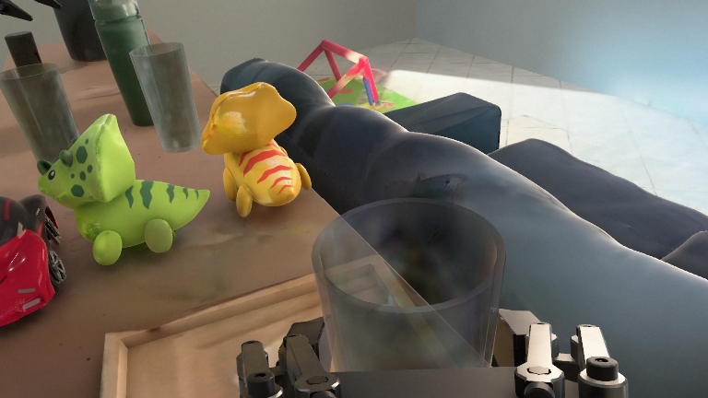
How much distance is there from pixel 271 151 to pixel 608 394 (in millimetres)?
471

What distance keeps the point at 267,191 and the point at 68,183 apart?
0.180m

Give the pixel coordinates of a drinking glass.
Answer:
(426, 259)

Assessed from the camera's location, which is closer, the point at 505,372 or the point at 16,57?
the point at 505,372

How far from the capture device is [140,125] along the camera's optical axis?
82.7 cm

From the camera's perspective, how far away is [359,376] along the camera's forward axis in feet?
0.451

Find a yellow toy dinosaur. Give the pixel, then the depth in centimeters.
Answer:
(250, 164), 53.8 centimeters

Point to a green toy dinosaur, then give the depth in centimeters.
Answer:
(112,213), 48.0 centimeters

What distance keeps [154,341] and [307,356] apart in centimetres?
29.8

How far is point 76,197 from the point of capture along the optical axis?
0.461 m

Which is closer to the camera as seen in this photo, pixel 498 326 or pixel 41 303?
pixel 498 326

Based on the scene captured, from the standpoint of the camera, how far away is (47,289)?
0.440m

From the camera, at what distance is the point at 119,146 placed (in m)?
0.474

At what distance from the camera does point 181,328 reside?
1.303 feet

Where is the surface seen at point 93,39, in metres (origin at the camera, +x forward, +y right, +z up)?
(1.223, -0.625, 0.384)

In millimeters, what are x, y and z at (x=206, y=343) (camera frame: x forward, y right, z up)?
(386, -112, -109)

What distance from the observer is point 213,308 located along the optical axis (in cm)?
40.5

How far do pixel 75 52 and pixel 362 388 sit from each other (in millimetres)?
1374

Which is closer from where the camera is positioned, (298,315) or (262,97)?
(298,315)

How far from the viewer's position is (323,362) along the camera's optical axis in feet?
0.591

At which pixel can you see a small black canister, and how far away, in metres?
(28, 53), 1.139 metres
